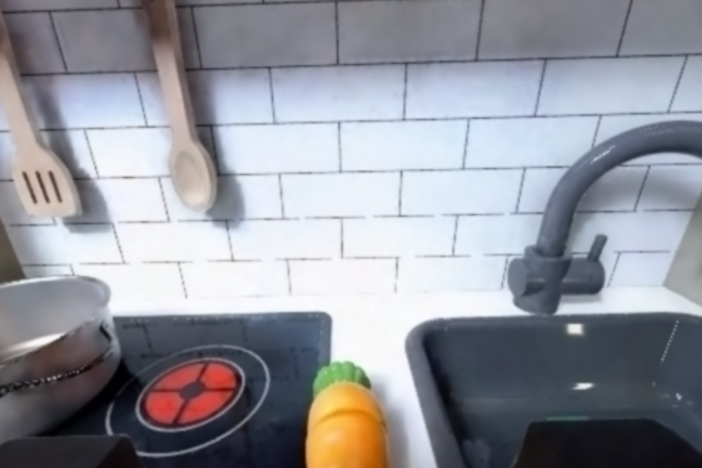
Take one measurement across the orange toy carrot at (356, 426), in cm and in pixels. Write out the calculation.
Real size ~ 3.6 cm
Edge pixels: (307, 426), (386, 426)
Size in pixels = 386 - 307 = 79 px
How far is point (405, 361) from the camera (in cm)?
23.7
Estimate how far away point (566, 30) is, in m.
0.241
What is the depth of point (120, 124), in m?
0.268
